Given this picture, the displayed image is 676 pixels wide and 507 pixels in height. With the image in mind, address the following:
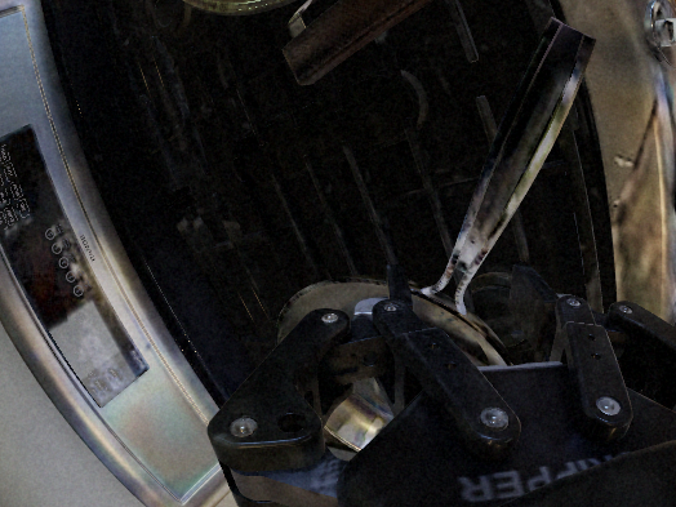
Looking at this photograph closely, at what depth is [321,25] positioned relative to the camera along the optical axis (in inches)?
6.64

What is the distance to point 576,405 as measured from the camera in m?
0.067

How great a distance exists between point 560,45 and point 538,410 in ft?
0.434

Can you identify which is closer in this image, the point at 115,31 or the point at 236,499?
the point at 236,499

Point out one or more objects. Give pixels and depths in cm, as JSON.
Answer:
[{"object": "silver frying pan", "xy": [483, 223], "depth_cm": 20.2}]

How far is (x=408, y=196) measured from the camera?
312 millimetres

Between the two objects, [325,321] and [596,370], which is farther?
[325,321]

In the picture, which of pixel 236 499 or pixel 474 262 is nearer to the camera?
pixel 236 499

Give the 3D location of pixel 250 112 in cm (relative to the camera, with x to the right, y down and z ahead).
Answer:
(-8.3, -13.1, 34.6)

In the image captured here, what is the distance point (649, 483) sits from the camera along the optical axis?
26 millimetres

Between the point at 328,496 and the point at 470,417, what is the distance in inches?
1.22

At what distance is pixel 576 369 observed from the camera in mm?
74

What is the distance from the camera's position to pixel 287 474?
0.230 feet

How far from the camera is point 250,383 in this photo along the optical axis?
8.5cm

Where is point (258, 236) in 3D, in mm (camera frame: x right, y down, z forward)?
(-87, -19, 424)

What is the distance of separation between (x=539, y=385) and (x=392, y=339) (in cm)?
4.0

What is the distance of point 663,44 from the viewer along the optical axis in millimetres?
165

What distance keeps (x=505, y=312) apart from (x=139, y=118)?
0.499 metres
